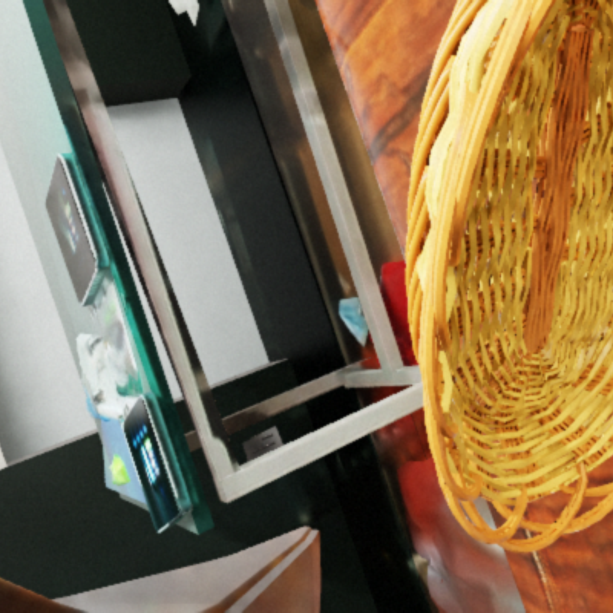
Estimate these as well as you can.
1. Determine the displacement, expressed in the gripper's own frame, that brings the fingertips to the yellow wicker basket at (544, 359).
right 5.2 centimetres, down 4.8 centimetres, forward 13.0 centimetres
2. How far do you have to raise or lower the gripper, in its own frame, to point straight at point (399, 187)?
down 3.8 centimetres
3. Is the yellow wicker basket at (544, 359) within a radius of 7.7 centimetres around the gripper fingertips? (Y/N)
N
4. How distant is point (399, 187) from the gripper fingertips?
30.5 centimetres
